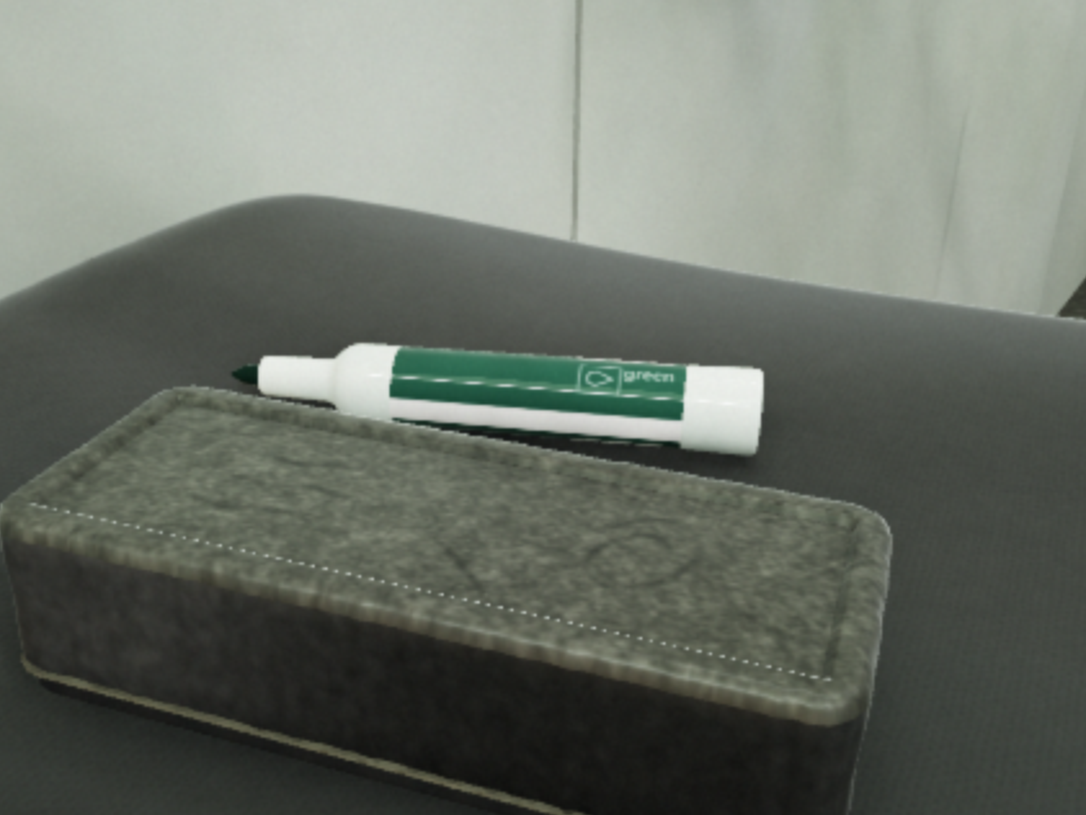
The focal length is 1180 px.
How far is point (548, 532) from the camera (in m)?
0.171
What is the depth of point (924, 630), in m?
0.203
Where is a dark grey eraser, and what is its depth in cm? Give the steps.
Position in the image: (158, 548)
Edges: (0, 546), (869, 706)
Size in pixels = sqrt((869 - 0)^2 + (706 - 546)^2) = 884 px
Physical size: about 12.1 cm
Distance = focal length * physical size / size in pixels = 1180 * 12.1 / 884 = 16.2 cm
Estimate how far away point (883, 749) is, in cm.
17.7
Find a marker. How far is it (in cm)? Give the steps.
Position in the image: (506, 393)
Edges: (240, 367), (760, 413)
Size in pixels = sqrt((760 - 240)^2 + (413 - 367)^2) = 522 px
Physical size: about 11.5 cm
Distance = focal length * physical size / size in pixels = 1180 * 11.5 / 522 = 26.0 cm
